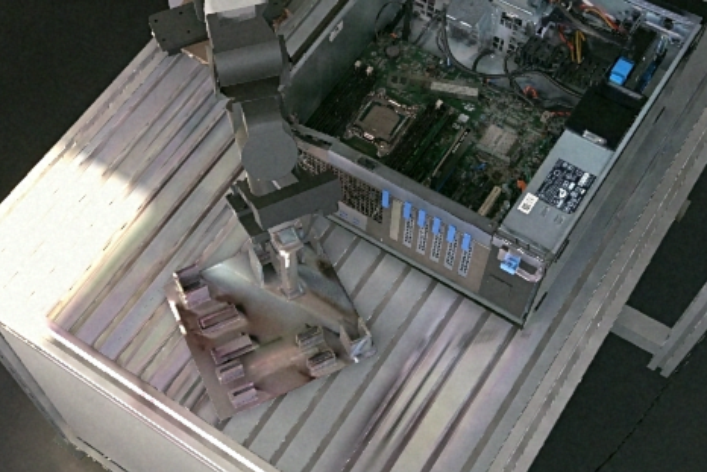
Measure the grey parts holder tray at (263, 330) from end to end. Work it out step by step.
Physical size ≈ 22.1 cm
Opposite edges: (189, 349), (342, 284)
Size in pixels = √((342 − 189)² + (349 − 284)²) = 166 px
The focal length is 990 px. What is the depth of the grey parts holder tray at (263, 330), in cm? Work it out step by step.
Distance = focal length × physical size ÷ size in pixels = 990 × 22.1 ÷ 166 = 131.8 cm
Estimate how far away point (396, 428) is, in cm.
122.2
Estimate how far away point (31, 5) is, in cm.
268.2
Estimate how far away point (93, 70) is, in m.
2.563
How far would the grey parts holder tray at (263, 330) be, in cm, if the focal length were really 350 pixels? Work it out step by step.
Distance = focal length × physical size ÷ size in pixels = 350 × 22.1 ÷ 166 = 46.6 cm
